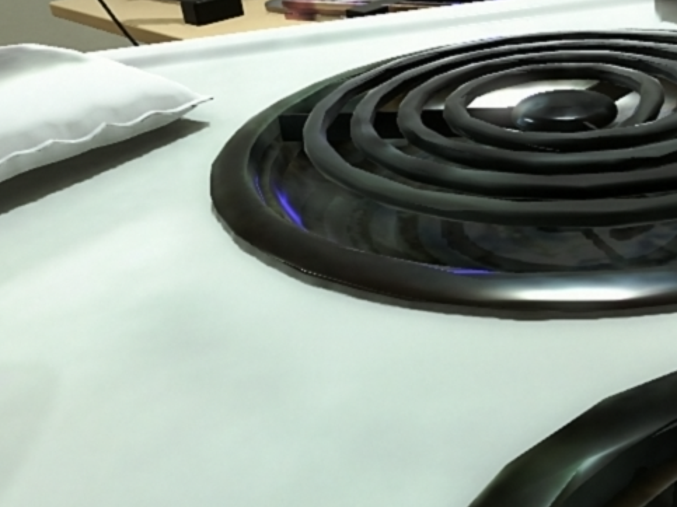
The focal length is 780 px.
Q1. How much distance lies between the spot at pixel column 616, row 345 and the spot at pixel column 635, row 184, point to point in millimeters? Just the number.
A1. 55

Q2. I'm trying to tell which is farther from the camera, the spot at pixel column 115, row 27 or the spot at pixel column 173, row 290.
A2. spot at pixel column 115, row 27

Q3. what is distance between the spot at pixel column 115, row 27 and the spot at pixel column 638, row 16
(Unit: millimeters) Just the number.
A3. 1158

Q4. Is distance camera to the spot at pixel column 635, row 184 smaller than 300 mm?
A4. yep

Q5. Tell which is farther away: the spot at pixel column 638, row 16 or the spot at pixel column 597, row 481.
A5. spot at pixel column 638, row 16

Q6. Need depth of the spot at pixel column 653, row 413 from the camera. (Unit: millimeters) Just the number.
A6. 129

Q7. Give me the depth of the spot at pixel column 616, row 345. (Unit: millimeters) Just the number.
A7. 154

